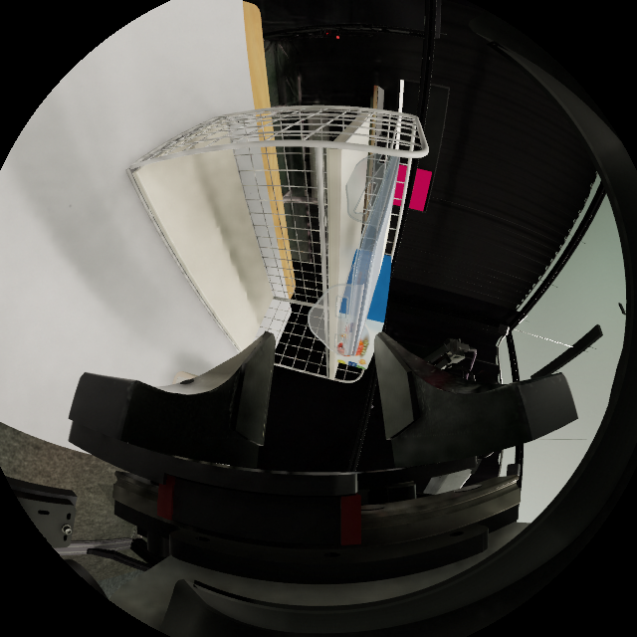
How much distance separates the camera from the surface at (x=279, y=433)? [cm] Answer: 130.6 cm
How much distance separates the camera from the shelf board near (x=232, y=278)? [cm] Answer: 35.9 cm
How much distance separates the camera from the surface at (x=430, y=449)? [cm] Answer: 6.9 cm
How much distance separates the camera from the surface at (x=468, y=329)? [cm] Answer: 170.1 cm
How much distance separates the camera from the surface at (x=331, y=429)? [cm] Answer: 133.2 cm
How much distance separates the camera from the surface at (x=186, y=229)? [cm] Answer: 23.5 cm
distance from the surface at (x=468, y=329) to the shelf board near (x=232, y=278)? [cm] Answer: 190.9 cm
